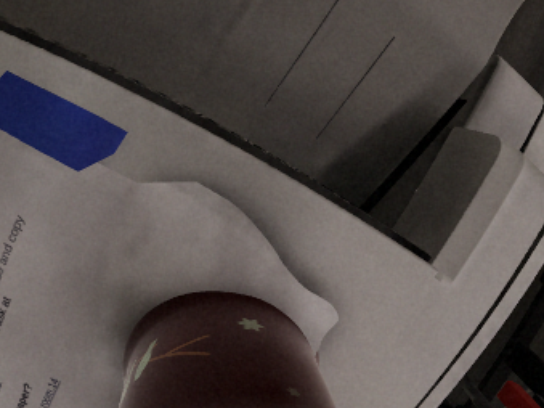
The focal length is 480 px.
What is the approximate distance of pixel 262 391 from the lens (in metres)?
0.130

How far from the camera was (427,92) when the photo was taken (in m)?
0.263

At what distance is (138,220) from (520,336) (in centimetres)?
148.4

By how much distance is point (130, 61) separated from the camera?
0.267 m

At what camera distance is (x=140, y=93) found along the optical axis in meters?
0.190

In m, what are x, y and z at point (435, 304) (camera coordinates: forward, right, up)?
(0.222, 0.081, -0.046)

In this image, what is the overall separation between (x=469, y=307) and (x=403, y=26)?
0.489ft

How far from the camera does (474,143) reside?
24.2 centimetres

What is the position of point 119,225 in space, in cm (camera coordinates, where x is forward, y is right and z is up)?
(19.1, -6.3, -0.8)

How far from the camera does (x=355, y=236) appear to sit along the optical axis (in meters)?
0.208

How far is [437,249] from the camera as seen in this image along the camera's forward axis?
0.228 meters

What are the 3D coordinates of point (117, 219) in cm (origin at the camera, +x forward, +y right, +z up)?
(19.1, -6.3, -0.6)

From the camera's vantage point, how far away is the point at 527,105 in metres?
0.261

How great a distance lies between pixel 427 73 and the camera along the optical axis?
257 millimetres
